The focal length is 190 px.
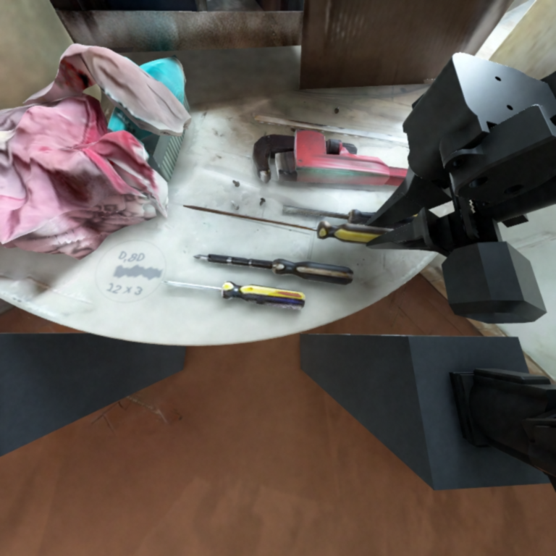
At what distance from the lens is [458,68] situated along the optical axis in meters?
0.09

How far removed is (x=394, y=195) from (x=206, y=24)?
28.7 centimetres

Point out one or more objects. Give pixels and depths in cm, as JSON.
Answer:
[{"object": "long screwdriver", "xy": [355, 236], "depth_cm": 20.6}, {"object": "red pipe wrench", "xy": [306, 158], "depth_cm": 24.5}, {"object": "black screwdriver", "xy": [338, 278], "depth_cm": 20.9}, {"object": "long flat metal strip", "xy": [358, 132], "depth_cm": 29.7}]

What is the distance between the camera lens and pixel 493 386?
183 mm

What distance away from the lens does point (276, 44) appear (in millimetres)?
255

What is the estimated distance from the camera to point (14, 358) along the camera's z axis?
0.24m

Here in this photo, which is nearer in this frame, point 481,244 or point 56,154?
point 481,244

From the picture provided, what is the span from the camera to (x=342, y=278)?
209 mm

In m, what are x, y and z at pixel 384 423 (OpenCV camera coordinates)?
(0.142, 0.193, 0.258)

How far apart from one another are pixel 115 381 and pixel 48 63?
1.633 ft

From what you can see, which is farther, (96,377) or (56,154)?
(96,377)

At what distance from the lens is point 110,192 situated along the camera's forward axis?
181 millimetres

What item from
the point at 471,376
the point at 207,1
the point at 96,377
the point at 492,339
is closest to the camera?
the point at 471,376

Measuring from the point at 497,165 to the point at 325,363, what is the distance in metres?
0.50

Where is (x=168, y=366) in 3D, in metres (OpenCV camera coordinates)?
(-0.363, 0.293, 0.640)

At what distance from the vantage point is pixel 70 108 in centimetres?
18.4

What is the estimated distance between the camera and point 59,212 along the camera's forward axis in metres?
0.17

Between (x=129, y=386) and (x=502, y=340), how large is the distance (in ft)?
2.22
